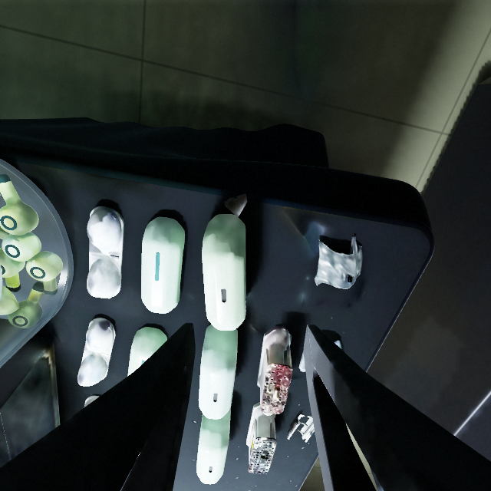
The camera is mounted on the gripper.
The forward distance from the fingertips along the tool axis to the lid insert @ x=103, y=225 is 5 centimetres.
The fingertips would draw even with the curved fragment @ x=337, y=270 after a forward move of 5 centimetres.
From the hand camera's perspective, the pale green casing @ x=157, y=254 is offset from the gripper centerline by 1 centimetre up.
